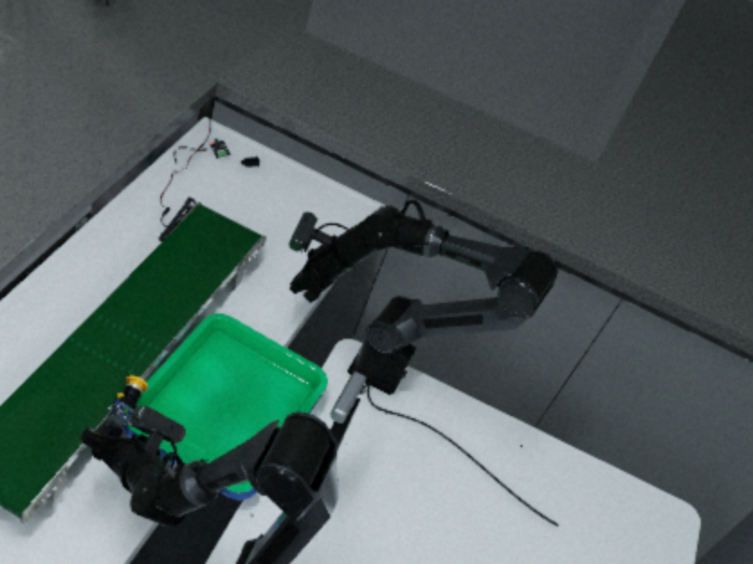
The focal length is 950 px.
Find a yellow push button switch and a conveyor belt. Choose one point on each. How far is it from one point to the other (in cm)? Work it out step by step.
Yellow push button switch: pixel (123, 413), depth ≈ 149.7 cm
Conveyor belt: pixel (58, 482), depth ≈ 144.1 cm
Offset in the image plane ≈ 13.3 cm
Depth offset = 149.7 - 144.1 = 5.6 cm
Straight-line distance = √(offset in the image plane² + depth offset²) = √(13.3² + 5.6²) = 14.4 cm
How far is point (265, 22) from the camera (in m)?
2.337
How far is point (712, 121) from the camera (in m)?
2.417
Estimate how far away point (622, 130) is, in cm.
230.9
